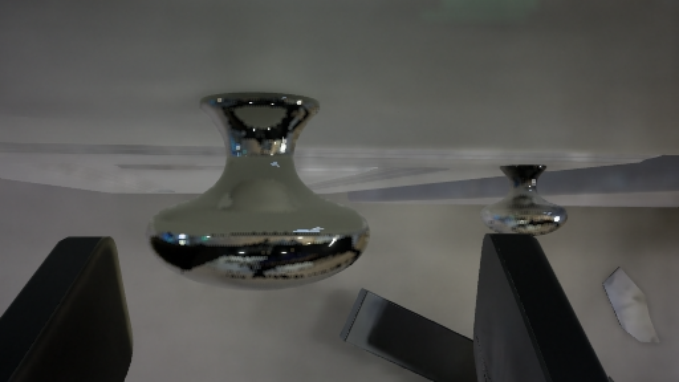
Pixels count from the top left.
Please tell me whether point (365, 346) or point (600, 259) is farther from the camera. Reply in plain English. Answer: Comparing how far point (365, 346) and point (600, 259) are from the camera, the farther is point (600, 259).
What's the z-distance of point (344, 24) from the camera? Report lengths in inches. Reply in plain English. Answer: Point (344, 24) sits 2.0 inches from the camera.
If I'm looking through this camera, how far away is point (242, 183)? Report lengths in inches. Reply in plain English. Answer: Measured from the camera, point (242, 183) is 3.3 inches away.
